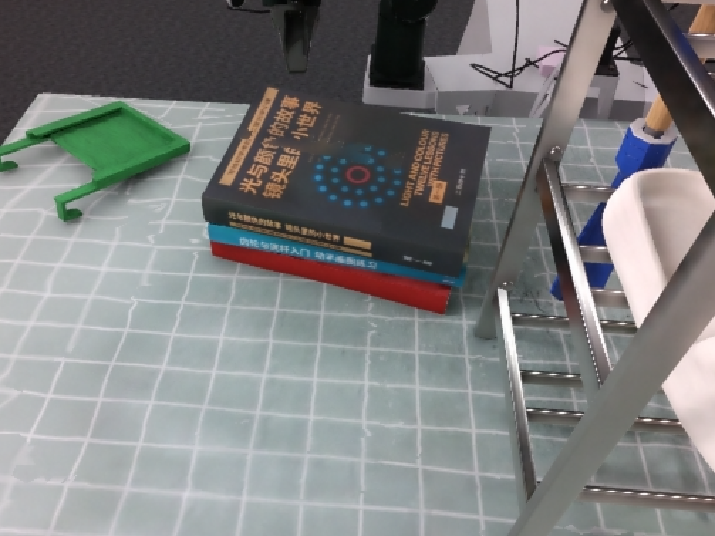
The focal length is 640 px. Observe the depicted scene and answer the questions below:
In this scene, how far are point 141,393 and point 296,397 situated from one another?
0.139m

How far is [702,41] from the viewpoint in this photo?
1.022ft

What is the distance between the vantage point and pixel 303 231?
2.026ft

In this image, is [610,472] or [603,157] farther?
[603,157]

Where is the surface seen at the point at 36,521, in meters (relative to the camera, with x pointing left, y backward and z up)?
(0.249, -0.488, -0.196)

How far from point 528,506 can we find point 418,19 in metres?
0.657

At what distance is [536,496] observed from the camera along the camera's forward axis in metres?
0.405

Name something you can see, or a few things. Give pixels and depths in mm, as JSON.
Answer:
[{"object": "black book", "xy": [326, 198], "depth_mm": 624}, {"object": "green tray", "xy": [110, 132], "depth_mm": 816}, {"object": "red book", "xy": [307, 268], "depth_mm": 660}]

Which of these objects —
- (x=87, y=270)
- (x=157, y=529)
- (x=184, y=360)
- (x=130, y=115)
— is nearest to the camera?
(x=157, y=529)

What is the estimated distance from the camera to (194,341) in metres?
0.614

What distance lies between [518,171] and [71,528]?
62.7cm

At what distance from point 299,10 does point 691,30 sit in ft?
1.473

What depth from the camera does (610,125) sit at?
893 mm

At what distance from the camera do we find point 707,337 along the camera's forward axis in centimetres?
31.7

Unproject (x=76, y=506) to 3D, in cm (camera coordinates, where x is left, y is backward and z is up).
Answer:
(22.2, -49.7, -18.8)

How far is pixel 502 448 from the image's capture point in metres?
0.556

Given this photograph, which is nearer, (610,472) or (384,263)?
(610,472)

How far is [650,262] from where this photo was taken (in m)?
0.377
